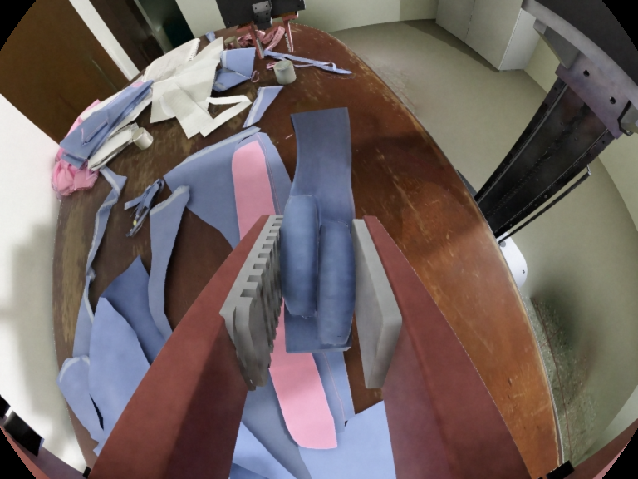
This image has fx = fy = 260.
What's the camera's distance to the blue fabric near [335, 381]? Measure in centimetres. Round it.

27 centimetres

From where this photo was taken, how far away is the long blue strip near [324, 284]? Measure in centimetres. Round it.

6 centimetres

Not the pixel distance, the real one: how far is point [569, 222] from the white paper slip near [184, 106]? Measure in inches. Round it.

75 inches

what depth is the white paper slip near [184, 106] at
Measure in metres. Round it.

0.45 metres

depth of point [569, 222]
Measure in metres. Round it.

1.02 metres

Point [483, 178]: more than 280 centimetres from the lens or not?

no

